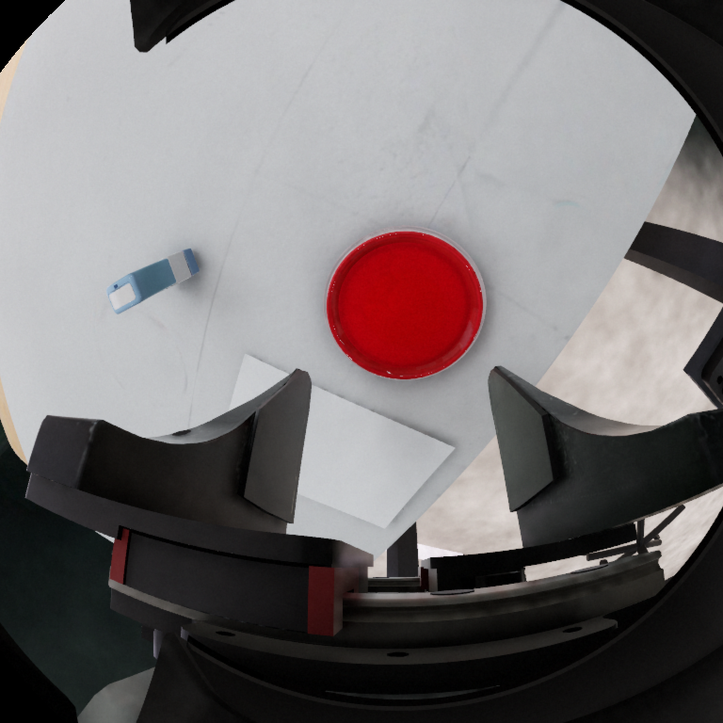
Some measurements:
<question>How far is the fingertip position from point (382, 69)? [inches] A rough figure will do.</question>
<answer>6 in.</answer>
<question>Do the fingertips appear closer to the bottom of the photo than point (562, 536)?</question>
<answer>No.</answer>
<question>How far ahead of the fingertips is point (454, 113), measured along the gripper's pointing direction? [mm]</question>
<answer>90 mm.</answer>
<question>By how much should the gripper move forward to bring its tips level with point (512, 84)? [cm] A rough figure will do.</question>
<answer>10 cm.</answer>
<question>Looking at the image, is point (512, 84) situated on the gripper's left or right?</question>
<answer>Right.</answer>
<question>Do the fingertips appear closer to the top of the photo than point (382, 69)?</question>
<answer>No.</answer>
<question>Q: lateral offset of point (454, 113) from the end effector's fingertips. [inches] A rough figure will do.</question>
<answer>Right by 1 in.</answer>
